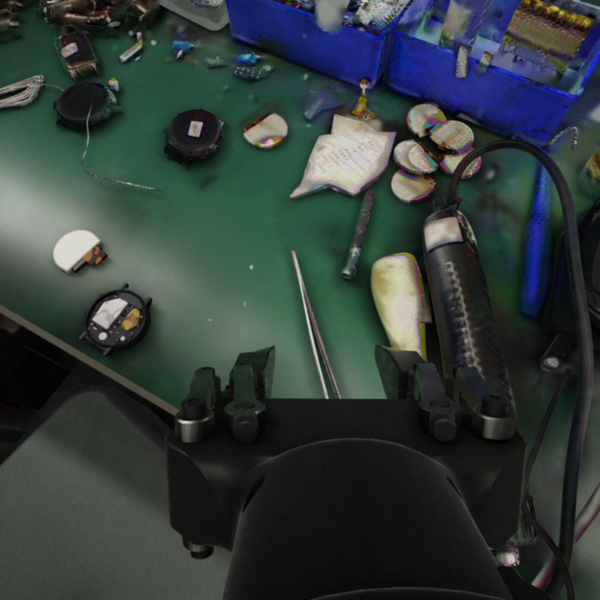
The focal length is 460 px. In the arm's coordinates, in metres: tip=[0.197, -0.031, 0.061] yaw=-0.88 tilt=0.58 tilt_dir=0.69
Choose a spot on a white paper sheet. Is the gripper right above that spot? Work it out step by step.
White paper sheet: at (363, 154)
Going straight down, the gripper lands at: (322, 376)
Error right in the picture ≈ 0.037 m
Error up in the picture ≈ 0.178 m
Picture right, in the arm's axes = (cos(yaw), sin(yaw)) = (cos(-0.88), sin(-0.88)) = (0.637, -0.771)
Picture up, in the arm's axes = (-sin(yaw), cos(yaw)) = (0.771, 0.637)
Move = error right · picture right + error up · picture up = 0.037 · (0.637, -0.771) + 0.178 · (0.771, 0.637) = (0.161, 0.085) m
New position = tip + move = (0.197, -0.031) + (0.161, 0.085) = (0.358, 0.054) m
Length of the move = √(0.161² + 0.085²) = 0.182 m
Lined up (within 0.02 m)? 0.182 ≥ 0.02, so no
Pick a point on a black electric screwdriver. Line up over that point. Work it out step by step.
Black electric screwdriver: at (453, 264)
Going straight down, the gripper lands at: (322, 376)
Error right in the picture ≈ 0.082 m
Error up in the picture ≈ 0.063 m
Picture right, in the arm's axes = (cos(yaw), sin(yaw)) = (cos(-0.88), sin(-0.88)) = (0.637, -0.771)
Picture up, in the arm's axes = (-sin(yaw), cos(yaw)) = (0.771, 0.637)
Move = error right · picture right + error up · picture up = 0.082 · (0.637, -0.771) + 0.063 · (0.771, 0.637) = (0.101, -0.023) m
New position = tip + move = (0.197, -0.031) + (0.101, -0.023) = (0.298, -0.054) m
Length of the move = √(0.101² + (-0.023)²) = 0.104 m
Lined up to begin with (within 0.02 m)? 0.104 ≥ 0.02, so no
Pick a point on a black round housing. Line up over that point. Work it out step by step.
Black round housing: at (198, 143)
Going straight down, the gripper lands at: (322, 376)
Error right in the picture ≈ -0.092 m
Error up in the picture ≈ 0.184 m
Picture right, in the arm's axes = (cos(yaw), sin(yaw)) = (cos(-0.88), sin(-0.88)) = (0.637, -0.771)
Picture up, in the arm's axes = (-sin(yaw), cos(yaw)) = (0.771, 0.637)
Move = error right · picture right + error up · picture up = -0.092 · (0.637, -0.771) + 0.184 · (0.771, 0.637) = (0.083, 0.188) m
New position = tip + move = (0.197, -0.031) + (0.083, 0.188) = (0.280, 0.157) m
Length of the move = √(0.083² + 0.188²) = 0.206 m
Lined up to begin with (within 0.02 m)? 0.206 ≥ 0.02, so no
